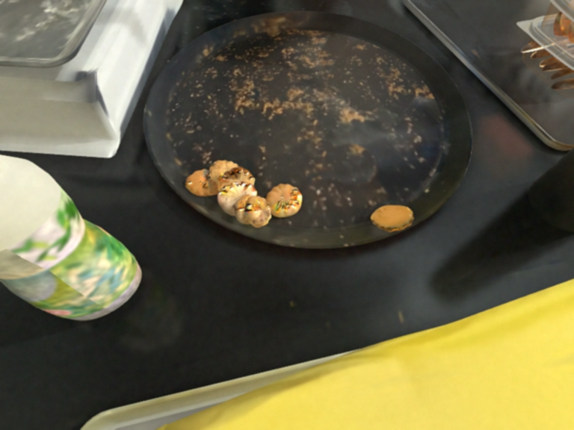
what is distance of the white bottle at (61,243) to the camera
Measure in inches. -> 8.4
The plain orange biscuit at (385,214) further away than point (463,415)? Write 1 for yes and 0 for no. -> 1
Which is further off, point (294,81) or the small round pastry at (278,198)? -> point (294,81)
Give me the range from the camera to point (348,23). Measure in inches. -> 20.7
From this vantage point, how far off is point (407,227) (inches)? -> 13.5
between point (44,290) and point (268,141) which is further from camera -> point (268,141)
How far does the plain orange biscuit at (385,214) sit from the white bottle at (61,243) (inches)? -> 11.2
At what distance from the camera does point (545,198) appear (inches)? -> 14.2
